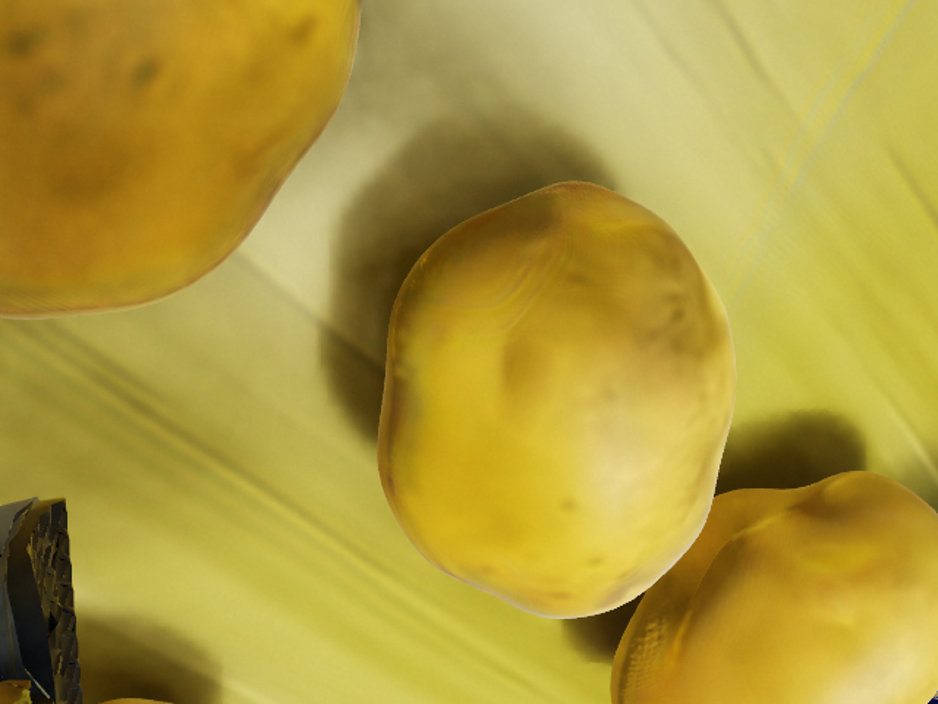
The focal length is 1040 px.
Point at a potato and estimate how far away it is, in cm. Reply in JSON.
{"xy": [564, 417], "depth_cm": 17.0}
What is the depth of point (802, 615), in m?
0.229
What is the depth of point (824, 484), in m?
0.251
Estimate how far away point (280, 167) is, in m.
0.152
